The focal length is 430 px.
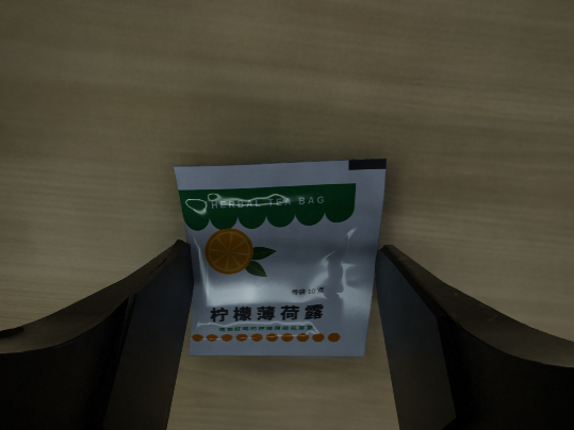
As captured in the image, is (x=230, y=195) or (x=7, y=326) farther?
(x=7, y=326)

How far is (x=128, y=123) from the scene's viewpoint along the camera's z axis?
0.151 meters

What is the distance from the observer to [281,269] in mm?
150

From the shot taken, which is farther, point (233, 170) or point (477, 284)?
point (477, 284)

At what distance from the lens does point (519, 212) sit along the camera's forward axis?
16.8 centimetres

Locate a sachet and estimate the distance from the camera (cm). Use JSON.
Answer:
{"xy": [287, 294], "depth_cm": 15.4}

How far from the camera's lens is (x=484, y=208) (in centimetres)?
16.7

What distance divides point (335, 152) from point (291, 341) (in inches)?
2.93

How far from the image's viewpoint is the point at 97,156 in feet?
0.511

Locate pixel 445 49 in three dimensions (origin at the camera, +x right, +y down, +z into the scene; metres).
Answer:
(0.052, -0.054, 0.143)

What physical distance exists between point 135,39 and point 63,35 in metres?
0.023

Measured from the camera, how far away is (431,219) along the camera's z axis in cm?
16.9

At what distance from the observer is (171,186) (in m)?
0.161

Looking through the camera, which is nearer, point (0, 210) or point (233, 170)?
point (233, 170)

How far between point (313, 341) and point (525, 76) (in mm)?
120

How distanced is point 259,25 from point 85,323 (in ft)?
0.341

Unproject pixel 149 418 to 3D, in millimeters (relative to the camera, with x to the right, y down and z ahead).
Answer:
(-35, 52, 106)

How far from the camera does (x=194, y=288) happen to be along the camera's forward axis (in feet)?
0.498
